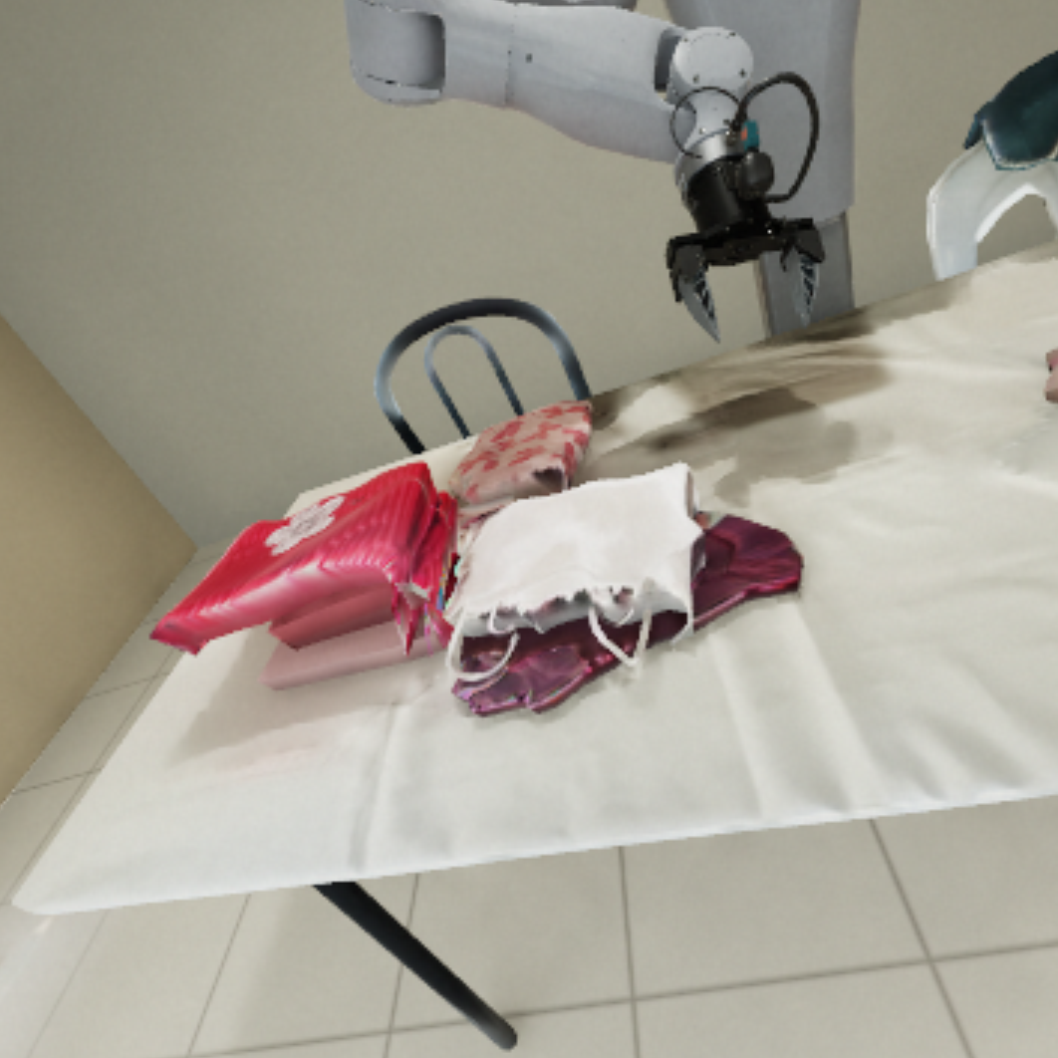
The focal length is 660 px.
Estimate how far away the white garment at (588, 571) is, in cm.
62.6
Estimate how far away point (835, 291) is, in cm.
93.5
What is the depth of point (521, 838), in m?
0.465
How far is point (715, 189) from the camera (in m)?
0.615
